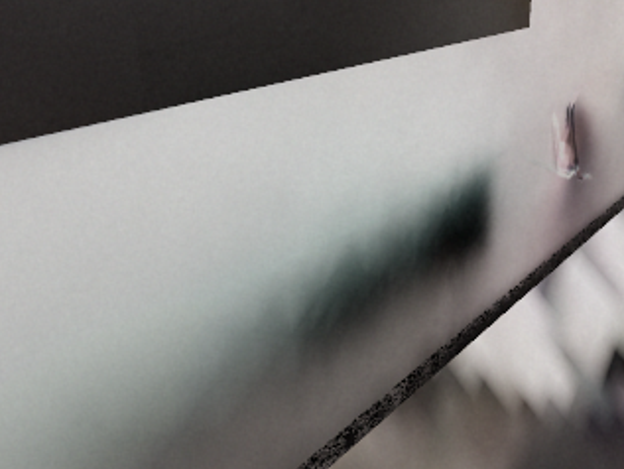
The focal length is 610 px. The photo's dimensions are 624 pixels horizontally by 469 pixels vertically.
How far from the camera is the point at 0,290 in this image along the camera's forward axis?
0.892m

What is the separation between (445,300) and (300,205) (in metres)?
0.829

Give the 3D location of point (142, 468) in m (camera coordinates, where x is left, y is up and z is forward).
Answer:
(0.328, -0.451, 1.179)

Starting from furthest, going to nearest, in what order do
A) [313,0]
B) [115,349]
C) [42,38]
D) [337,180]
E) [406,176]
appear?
[406,176] → [337,180] → [313,0] → [115,349] → [42,38]

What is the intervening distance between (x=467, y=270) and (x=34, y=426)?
147.5 cm

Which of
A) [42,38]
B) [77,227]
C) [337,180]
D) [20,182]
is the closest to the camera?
[42,38]

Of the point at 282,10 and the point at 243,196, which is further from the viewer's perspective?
the point at 243,196

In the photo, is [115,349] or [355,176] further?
[355,176]

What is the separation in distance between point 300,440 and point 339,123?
793 mm

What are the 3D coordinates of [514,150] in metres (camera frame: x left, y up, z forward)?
(-0.702, 0.292, 2.163)

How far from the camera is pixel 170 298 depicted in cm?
114.2

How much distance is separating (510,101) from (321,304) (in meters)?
1.042

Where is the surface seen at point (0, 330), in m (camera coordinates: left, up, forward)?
(0.472, -0.145, 0.906)

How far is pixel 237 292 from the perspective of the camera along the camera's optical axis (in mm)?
1274

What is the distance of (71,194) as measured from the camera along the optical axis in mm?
946

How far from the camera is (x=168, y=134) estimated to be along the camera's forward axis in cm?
106.0

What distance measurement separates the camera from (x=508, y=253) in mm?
2309

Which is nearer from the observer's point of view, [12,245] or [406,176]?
[12,245]

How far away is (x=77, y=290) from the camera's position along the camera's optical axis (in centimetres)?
99.0

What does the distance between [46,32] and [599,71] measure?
245.4 cm

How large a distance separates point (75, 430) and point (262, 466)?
21.64 inches

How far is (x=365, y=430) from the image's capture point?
1.788 meters

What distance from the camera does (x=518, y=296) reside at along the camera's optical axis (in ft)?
8.107
